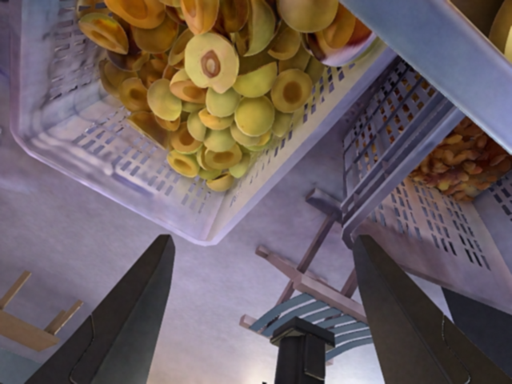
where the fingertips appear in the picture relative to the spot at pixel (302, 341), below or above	above
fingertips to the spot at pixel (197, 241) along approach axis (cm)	23
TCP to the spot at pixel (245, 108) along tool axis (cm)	28
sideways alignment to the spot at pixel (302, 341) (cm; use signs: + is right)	5
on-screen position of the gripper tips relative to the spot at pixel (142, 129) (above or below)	below
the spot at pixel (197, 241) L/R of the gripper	left
